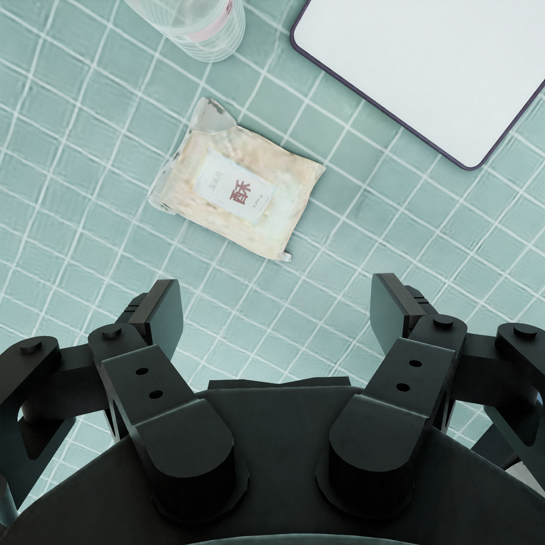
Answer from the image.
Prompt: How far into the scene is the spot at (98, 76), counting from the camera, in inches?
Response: 15.1

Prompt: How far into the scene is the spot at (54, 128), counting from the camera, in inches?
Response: 15.7

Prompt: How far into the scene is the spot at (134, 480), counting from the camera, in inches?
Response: 2.6

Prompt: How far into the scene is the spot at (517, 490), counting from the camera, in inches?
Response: 2.4

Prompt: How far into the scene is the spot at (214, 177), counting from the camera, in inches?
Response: 15.0

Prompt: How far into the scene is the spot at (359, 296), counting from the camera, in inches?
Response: 18.0

